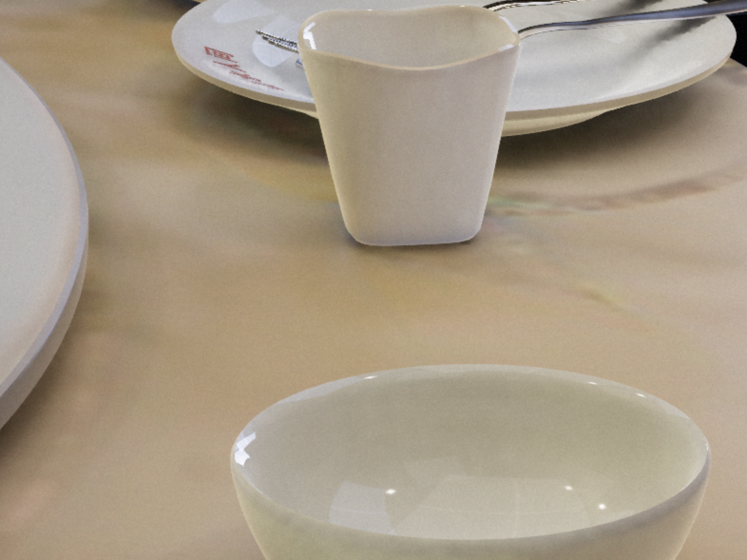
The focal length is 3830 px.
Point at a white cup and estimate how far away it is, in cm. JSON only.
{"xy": [426, 153], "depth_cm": 121.0}
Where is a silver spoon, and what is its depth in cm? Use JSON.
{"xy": [699, 10], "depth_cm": 140.7}
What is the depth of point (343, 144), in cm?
121.1
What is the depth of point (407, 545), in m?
0.89
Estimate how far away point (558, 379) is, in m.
1.00
